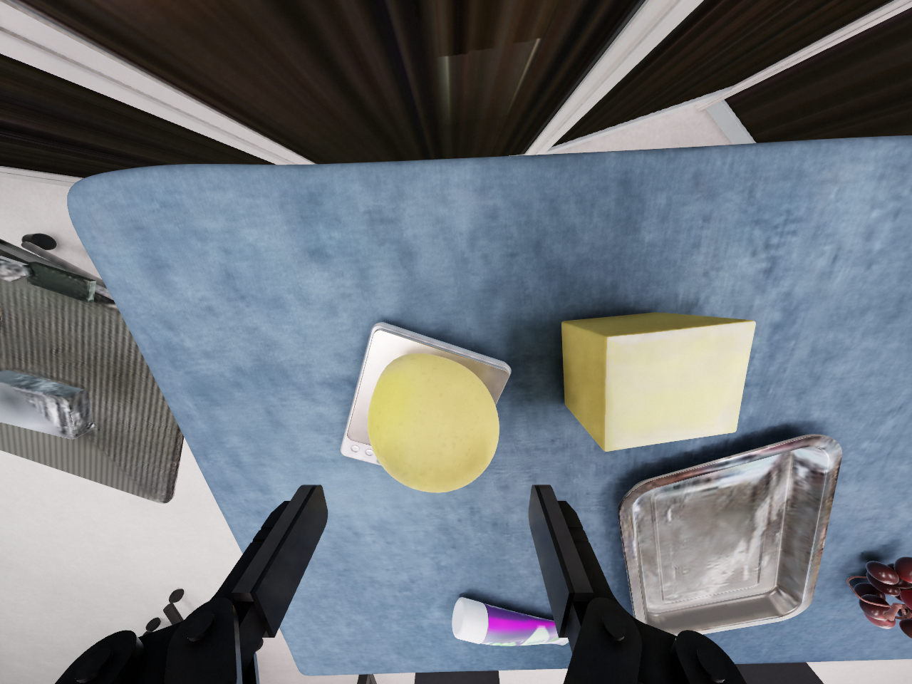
how much do i slide the jaws over and up or down so they're lined up on the silver metal tray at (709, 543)
In cm, please. Answer in a sentence.

27.6 cm to the right and 19.4 cm down should do it.

how do i move the hand so it points straight at the yellow pear, left/right and up/down
In cm, please. Answer in a sentence.

Jog 0.1 cm to the left and 1.2 cm up.

Estimate the gripper-frame move that brings the fingertips to the surface at (738, 390). In cm, please. Reply in plain English.

Approximately 16.1 cm to the right, 2.7 cm up and 3.7 cm forward.

How far away from the fingertips is the surface at (871, 274) (cm)? Answer in a sentence.

It's 32.6 cm.

how to center the jaws on the yellow block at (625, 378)? left or right, up or down, how much
In cm, please. Answer in a sentence.

Move the gripper 10.0 cm to the right and 3.4 cm up.

